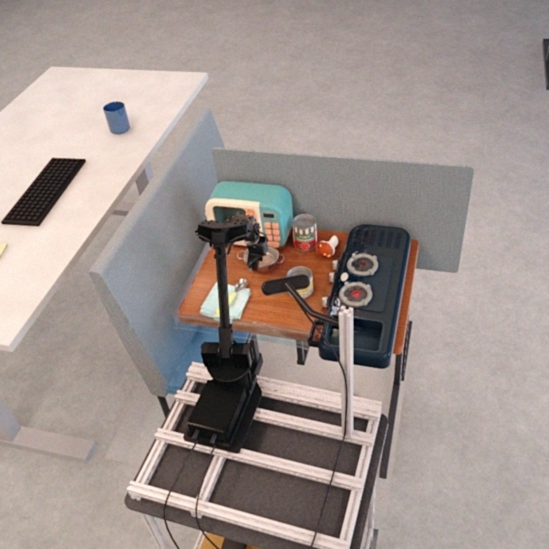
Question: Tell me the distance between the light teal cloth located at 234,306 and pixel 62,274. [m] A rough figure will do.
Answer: 0.5 m

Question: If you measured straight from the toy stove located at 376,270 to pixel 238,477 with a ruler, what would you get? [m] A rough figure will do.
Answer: 0.6 m

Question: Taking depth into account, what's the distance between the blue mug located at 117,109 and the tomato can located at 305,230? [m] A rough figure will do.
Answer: 1.0 m

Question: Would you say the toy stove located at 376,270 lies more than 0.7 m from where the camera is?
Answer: yes

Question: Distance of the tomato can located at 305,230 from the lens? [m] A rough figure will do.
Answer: 1.7 m

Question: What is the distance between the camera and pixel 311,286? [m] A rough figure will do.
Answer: 1.6 m

